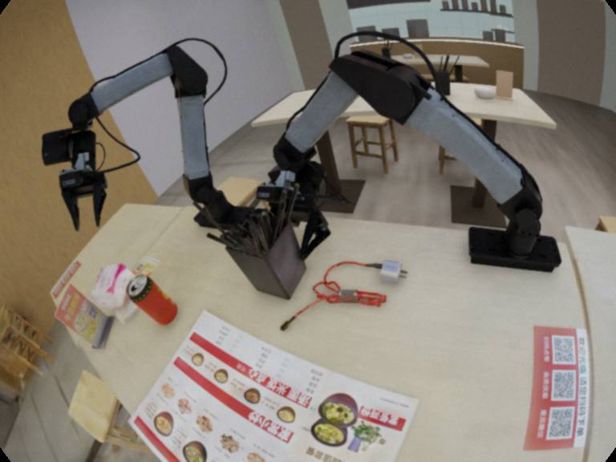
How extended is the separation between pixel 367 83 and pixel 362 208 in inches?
58.51

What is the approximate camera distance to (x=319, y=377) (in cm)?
34.5

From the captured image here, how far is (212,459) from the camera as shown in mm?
266

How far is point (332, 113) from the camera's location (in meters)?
0.387

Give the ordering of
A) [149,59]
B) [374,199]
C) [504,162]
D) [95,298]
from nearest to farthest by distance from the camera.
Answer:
[504,162] → [149,59] → [95,298] → [374,199]

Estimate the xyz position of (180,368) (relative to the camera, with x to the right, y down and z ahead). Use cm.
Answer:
(-24.0, 25.8, 39.8)

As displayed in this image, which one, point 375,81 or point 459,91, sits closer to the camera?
point 375,81

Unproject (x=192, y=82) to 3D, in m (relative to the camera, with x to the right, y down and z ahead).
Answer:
(-0.243, -0.314, 0.449)

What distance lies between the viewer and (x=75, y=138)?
14.09 inches

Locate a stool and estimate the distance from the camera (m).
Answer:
(103, 407), 0.608 m

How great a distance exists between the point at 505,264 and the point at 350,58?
1.409ft

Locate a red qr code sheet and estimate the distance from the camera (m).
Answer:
(552, 382), 0.212 m

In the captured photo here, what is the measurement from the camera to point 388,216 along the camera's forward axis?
5.361ft

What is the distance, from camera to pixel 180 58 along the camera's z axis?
0.405 metres

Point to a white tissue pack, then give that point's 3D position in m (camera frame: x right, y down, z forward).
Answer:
(127,312), at (-0.444, 0.201, 0.511)

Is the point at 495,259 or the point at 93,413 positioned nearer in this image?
the point at 495,259

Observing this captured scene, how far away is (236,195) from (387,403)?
1324mm

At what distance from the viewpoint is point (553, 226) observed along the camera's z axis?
3.792 ft

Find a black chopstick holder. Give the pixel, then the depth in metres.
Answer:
[272,273], 0.405 metres

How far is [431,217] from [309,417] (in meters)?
1.494

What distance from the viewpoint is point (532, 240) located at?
0.321m
